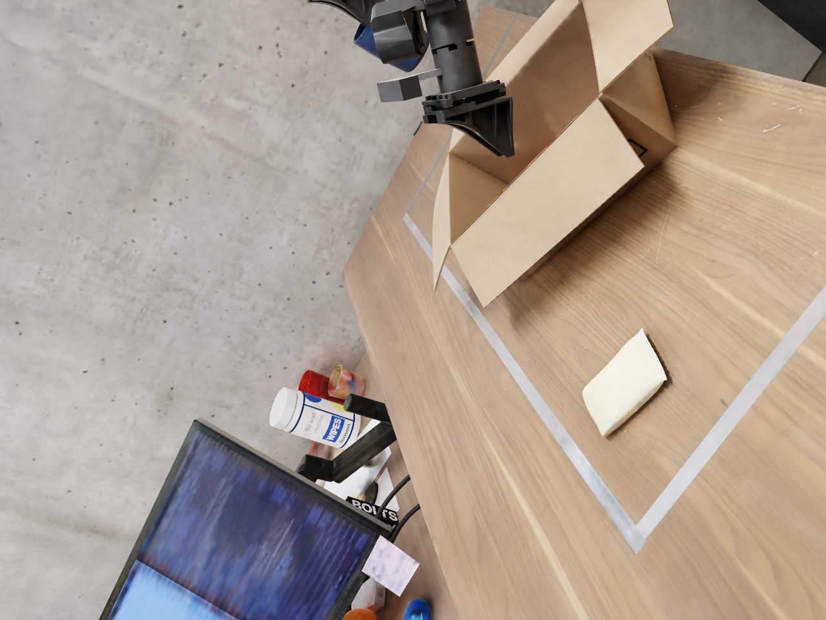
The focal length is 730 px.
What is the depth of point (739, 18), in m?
1.844
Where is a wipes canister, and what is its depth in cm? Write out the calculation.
Location: (322, 425)
Opposite edges: (273, 404), (358, 433)
Span in the image = √((358 - 273)² + (433 - 404)²) = 90 px
Physical span ≈ 22.8 cm
Distance = focal length · physical span / span in the image = 730 · 22.8 / 90 = 184.9 cm
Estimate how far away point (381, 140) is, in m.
1.784
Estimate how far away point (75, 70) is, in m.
1.573
